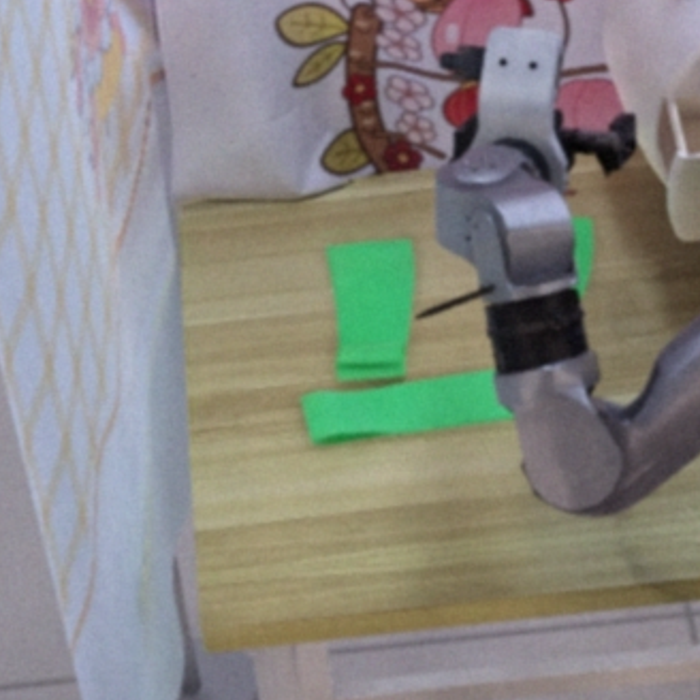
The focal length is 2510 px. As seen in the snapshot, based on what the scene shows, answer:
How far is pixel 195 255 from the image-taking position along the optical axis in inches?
79.43

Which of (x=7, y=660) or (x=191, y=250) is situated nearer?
(x=191, y=250)

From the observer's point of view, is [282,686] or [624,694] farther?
[624,694]

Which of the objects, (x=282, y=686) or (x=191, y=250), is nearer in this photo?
(x=282, y=686)

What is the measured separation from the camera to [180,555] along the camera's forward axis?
2806 millimetres

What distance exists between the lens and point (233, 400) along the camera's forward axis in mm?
1885

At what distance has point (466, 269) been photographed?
6.473 feet

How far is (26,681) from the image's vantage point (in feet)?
8.819

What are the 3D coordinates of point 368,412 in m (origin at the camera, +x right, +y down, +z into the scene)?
(0.013, 0.046, 1.853)

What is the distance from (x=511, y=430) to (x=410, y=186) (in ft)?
0.994

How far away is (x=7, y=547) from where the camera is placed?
9.318 feet

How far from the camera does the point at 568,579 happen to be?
1.720 metres

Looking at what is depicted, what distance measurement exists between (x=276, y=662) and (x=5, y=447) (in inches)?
48.27

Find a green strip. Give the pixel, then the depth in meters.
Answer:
(333,417), 1.849 meters

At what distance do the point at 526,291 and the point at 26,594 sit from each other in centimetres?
141.2

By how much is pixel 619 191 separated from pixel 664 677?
2.040 feet

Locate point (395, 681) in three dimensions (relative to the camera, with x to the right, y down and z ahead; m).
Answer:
(0.045, 0.323, 2.451)

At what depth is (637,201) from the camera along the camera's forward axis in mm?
2017
